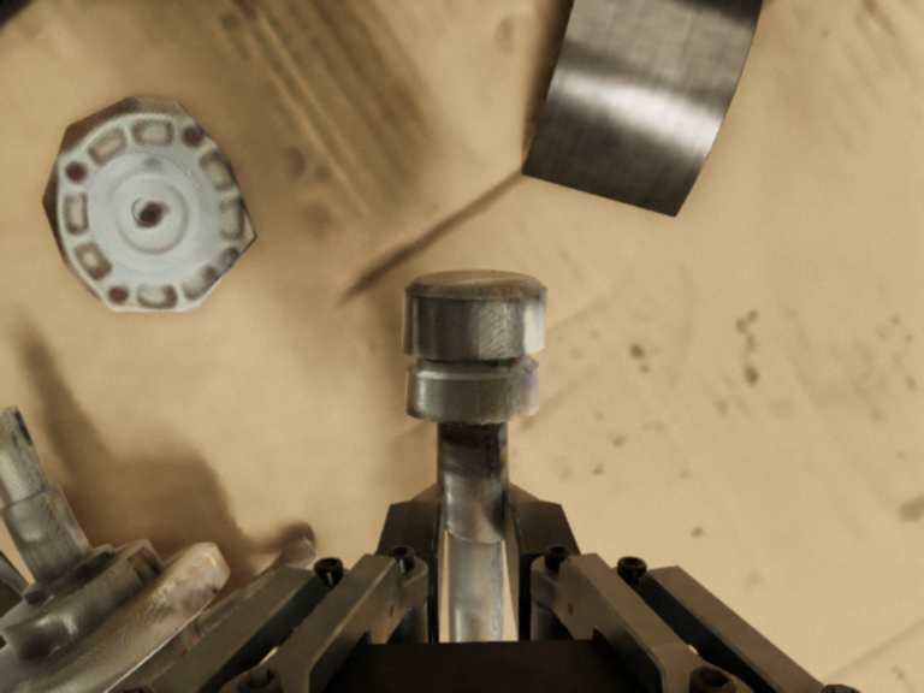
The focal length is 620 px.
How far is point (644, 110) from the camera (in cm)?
22.0
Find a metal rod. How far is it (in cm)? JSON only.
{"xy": [458, 312], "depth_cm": 14.4}
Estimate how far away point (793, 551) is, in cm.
26.5
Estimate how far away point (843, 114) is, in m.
0.240
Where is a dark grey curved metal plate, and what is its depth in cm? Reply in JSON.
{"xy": [632, 142], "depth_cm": 22.6}
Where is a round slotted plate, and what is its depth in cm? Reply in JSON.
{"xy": [141, 246], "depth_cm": 24.3}
